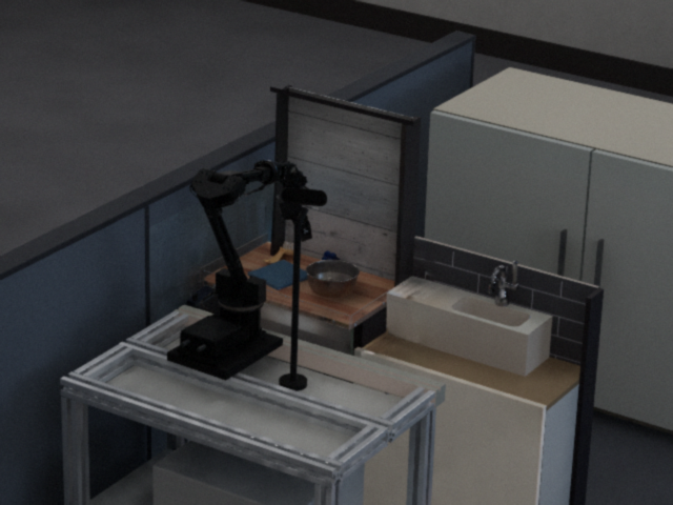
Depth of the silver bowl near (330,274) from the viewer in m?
Approximately 4.7 metres

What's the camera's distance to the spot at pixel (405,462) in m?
Approximately 4.6 metres

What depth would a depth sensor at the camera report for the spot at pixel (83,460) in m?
Approximately 4.3 metres

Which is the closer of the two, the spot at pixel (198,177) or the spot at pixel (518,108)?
The spot at pixel (198,177)

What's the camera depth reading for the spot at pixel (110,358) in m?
Approximately 4.3 metres

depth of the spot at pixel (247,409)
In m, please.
Approximately 4.2 metres

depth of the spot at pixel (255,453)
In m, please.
Approximately 4.0 metres

